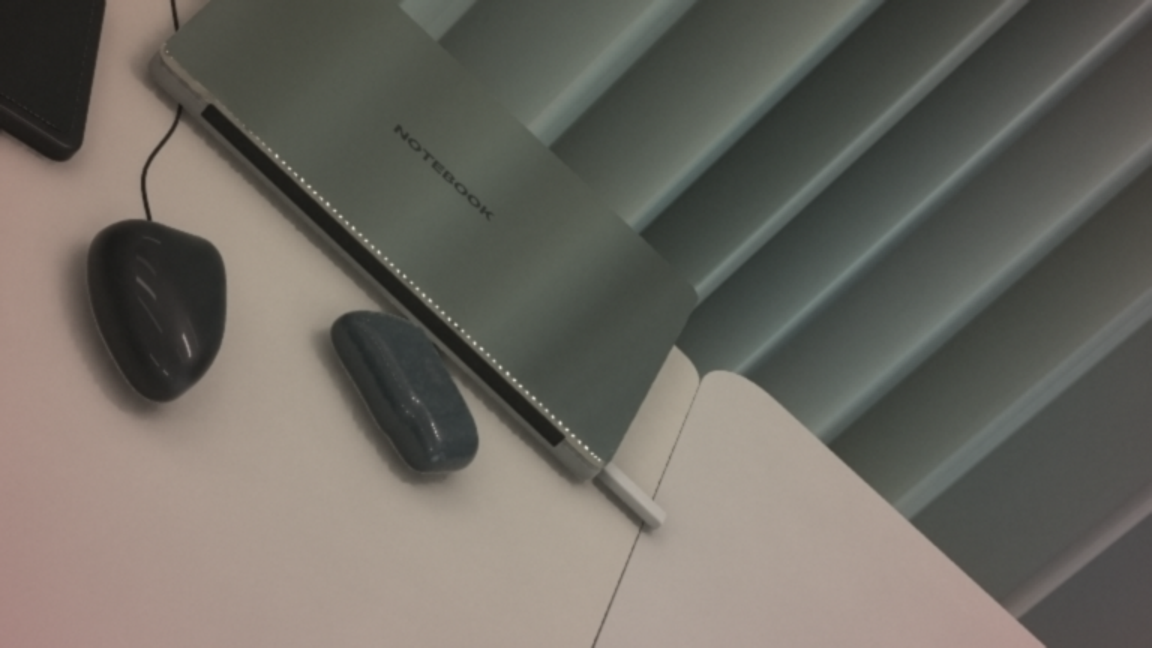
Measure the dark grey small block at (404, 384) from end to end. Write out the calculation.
Actual span ≈ 8.4 cm
Endpoints: (362, 310), (455, 472)
Apparent span = √((455 - 362)² + (472 - 310)²) = 187 px
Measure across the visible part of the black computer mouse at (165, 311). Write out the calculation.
Actual span ≈ 5.7 cm
Endpoints: (91, 311), (226, 311)
Apparent span = 226 - 91 = 135 px
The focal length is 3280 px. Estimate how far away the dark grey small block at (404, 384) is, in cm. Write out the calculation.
Distance = focal length × actual span / apparent span = 3280 × 8.4 / 187 = 147.3 cm
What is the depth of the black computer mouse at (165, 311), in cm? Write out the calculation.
Distance = focal length × actual span / apparent span = 3280 × 5.7 / 135 = 138.5 cm
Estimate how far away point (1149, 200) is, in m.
3.22
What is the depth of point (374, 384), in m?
1.45
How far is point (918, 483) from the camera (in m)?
3.37
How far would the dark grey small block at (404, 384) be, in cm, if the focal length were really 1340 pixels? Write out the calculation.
Distance = focal length × actual span / apparent span = 1340 × 8.4 / 187 = 60.2 cm
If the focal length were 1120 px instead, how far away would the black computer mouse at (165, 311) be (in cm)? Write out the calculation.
Distance = focal length × actual span / apparent span = 1120 × 5.7 / 135 = 47.3 cm
